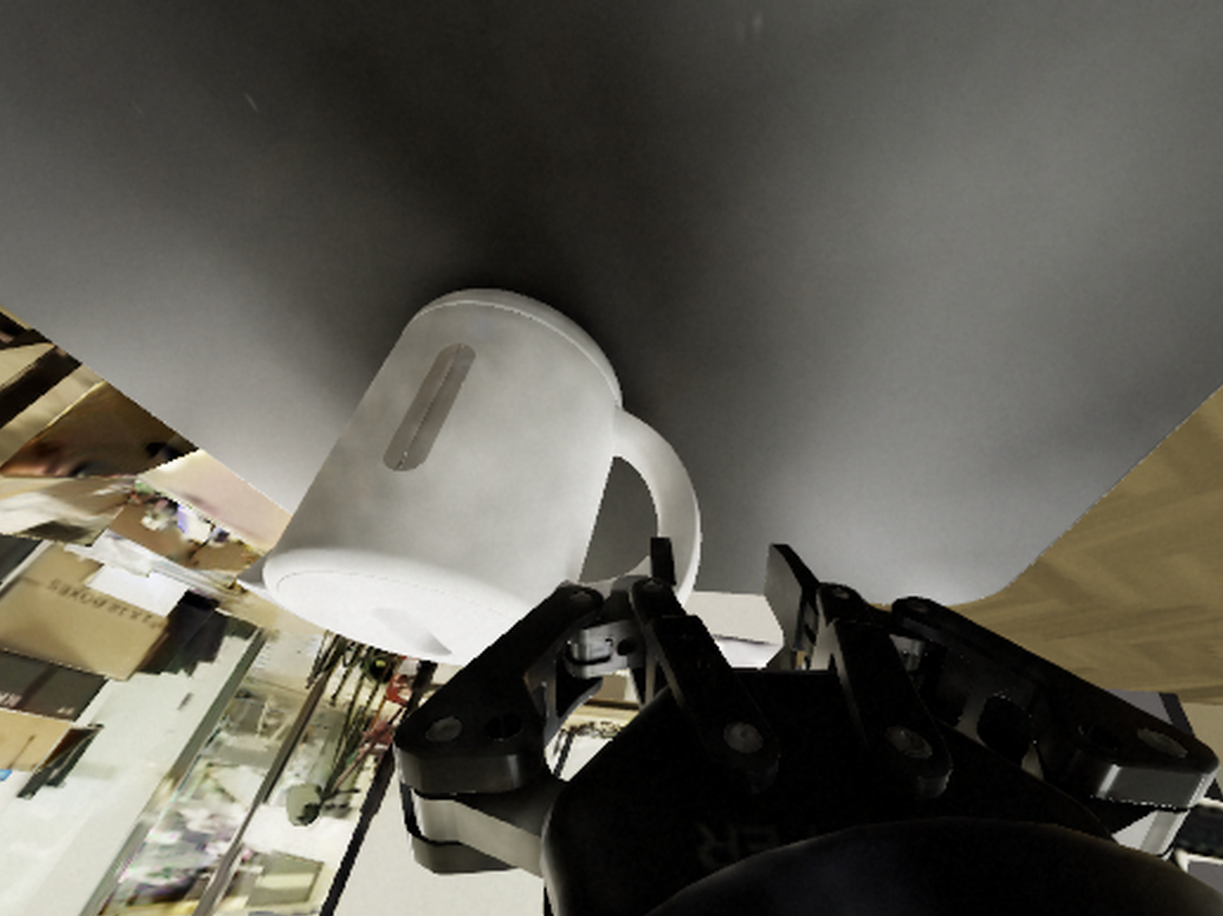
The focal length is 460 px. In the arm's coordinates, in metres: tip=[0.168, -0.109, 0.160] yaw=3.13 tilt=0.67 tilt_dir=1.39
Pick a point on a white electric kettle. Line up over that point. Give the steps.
White electric kettle: pixel (533, 398)
Going straight down, the gripper lands at: (733, 345)
Gap right in the picture ≈ -0.088 m
Gap up in the picture ≈ 0.007 m (measured in the arm's xy plane; from this camera angle, the point appears below the landing spot)
Picture right, in the arm's axes = (cos(yaw), sin(yaw)) = (cos(3.13), sin(3.13)) = (-1.000, 0.012)
Picture up, in the arm's axes = (-sin(yaw), cos(yaw)) = (-0.012, -1.000)
Move = gap right * picture right + gap up * picture up = -0.088 * (-1.000, 0.012) + 0.007 * (-0.012, -1.000) = (0.088, -0.008) m
Target = tip + move = (0.168, -0.109) + (0.088, -0.008) = (0.256, -0.117) m
Distance to move = sqrt(0.088^2 + (-0.008)^2) = 0.088 m
Lined up before the move (within 0.02 m)? 0.088 >= 0.02, so no
